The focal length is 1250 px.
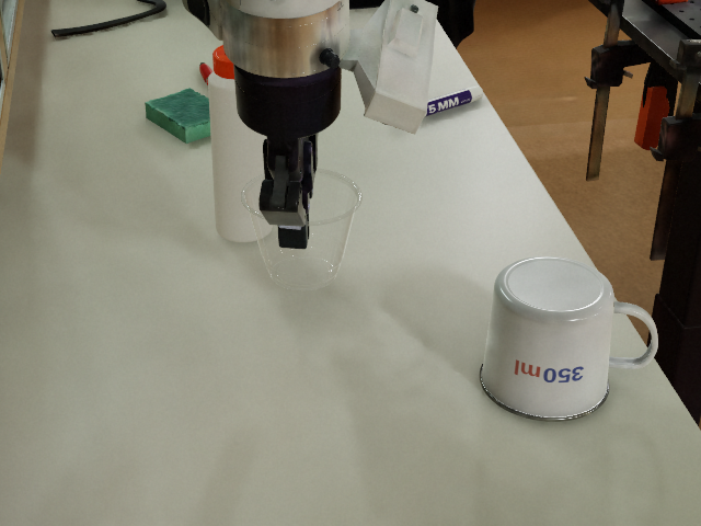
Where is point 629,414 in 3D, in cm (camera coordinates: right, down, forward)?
(20.5, 11.2, 92.1)

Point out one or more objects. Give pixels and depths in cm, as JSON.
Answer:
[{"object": "white mug", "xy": [533, 369], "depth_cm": 89.5}, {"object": "green sponge", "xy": [187, 125], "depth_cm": 128.7}]

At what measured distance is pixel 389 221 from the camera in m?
1.160

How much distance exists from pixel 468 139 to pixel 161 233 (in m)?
0.357

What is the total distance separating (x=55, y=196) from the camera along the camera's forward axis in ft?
3.921

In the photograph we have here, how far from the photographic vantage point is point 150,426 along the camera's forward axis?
90.3 cm

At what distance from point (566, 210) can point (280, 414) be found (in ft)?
6.237

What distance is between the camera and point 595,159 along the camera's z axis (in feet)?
4.954

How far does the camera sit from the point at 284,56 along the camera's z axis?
32.08 inches

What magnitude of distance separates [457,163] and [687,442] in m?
0.451

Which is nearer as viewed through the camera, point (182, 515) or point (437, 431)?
point (182, 515)

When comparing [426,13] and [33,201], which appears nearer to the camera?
[426,13]

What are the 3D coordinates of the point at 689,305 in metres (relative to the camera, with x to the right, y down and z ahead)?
(0.401, 0.050, 1.479)

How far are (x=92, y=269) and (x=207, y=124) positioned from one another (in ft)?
0.896

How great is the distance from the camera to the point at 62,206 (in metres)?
1.179

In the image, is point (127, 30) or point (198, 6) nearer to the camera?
point (198, 6)

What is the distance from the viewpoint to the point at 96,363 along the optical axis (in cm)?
96.8

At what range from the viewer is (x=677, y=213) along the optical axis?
4.856 ft
